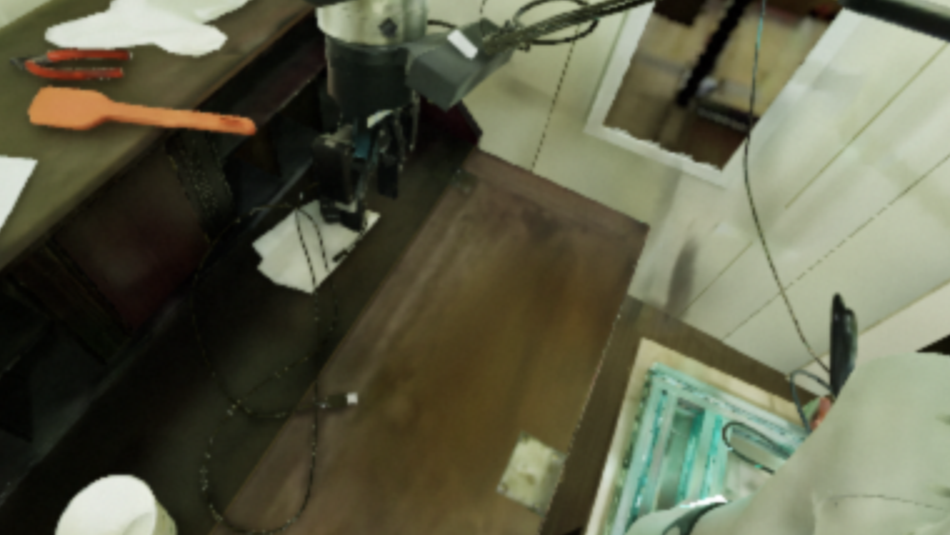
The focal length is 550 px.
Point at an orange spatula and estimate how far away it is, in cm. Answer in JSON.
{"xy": [53, 103], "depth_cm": 58.9}
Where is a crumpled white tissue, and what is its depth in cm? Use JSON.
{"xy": [193, 1], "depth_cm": 70.6}
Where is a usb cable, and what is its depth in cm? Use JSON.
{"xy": [341, 398], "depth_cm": 70.6}
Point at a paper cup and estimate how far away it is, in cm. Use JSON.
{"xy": [126, 516], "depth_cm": 59.7}
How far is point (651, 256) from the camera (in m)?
1.613
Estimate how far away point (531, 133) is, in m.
1.506
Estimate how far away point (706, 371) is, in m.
0.797
